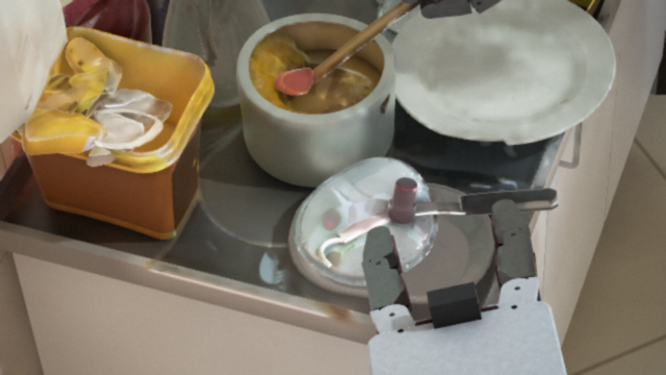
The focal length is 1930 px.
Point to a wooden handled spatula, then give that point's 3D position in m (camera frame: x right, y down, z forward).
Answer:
[292, 79], at (-0.043, -0.117, 2.089)

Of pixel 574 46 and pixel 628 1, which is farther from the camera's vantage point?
pixel 628 1

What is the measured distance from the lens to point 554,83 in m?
2.157

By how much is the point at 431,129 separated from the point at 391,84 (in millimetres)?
75

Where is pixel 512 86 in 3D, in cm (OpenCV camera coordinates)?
(20.1, -11.2, 215.9)

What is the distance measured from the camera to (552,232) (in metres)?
2.484

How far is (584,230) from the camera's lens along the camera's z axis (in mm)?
2782

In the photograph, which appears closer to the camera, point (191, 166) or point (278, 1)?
point (191, 166)

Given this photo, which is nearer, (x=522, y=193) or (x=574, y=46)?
(x=522, y=193)

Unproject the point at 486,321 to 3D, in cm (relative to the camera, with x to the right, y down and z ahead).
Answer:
(12.6, 11.0, 158.4)

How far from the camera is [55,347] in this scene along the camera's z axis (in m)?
2.289

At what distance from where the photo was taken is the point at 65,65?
6.808ft

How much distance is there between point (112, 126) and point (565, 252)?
2.881 feet

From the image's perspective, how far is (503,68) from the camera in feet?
7.153

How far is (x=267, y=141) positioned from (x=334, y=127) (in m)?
0.082

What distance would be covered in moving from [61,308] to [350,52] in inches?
18.31

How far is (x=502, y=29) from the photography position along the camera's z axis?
2.223 meters

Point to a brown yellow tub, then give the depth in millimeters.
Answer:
[95,133], 1904 millimeters

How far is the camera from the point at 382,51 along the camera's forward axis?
2095 millimetres
